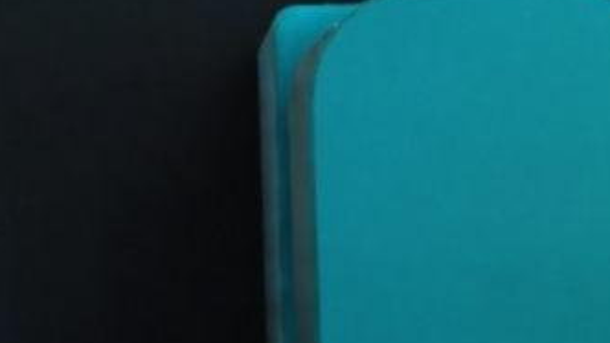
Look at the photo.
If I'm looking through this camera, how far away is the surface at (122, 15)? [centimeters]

13.0

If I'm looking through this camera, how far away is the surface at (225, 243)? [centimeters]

13.3

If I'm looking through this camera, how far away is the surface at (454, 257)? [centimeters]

7.7

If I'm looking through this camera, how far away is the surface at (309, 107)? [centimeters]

7.6

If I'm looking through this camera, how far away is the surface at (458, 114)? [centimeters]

7.6

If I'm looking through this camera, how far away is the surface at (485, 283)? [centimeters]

7.7

